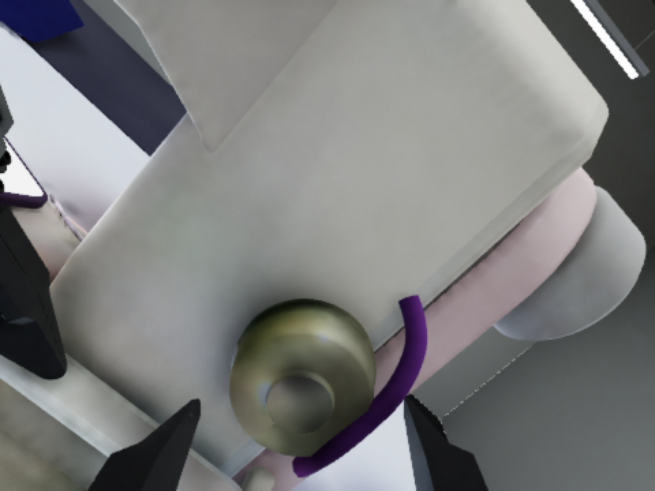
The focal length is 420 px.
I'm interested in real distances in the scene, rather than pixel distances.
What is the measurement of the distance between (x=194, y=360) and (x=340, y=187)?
0.089m

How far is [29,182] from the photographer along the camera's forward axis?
0.283m

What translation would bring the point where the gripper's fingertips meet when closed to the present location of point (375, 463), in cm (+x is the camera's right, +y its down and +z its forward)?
(5.2, 14.1, 23.1)

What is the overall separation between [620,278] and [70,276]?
221mm

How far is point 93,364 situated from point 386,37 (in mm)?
164

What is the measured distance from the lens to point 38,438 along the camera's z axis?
174mm

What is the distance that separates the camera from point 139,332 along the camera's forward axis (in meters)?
0.164

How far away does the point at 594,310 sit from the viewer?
0.560ft

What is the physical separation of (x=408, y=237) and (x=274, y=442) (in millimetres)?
88

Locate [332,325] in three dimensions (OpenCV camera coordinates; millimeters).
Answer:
(2, 28, 147)

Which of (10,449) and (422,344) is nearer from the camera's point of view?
(422,344)

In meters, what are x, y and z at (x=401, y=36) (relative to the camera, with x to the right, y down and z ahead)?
(0.025, -0.069, 0.138)

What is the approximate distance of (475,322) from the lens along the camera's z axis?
0.549ft

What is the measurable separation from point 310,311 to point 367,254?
0.030 m

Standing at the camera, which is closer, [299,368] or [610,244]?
[299,368]

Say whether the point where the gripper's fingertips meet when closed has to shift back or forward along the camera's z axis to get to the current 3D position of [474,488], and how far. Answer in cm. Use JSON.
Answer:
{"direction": "back", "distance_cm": 4.9}

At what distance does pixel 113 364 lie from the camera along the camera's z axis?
16.8 centimetres

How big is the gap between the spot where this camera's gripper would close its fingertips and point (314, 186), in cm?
7.6

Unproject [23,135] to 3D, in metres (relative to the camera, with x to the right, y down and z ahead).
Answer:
(-0.240, -0.087, 0.338)

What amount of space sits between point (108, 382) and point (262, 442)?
69mm

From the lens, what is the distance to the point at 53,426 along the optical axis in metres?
0.175

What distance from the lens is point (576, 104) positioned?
5.87 inches

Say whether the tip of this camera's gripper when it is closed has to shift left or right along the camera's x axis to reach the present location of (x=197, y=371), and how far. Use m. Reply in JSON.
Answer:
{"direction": "left", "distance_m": 0.044}

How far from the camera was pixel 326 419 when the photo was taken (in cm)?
14.3
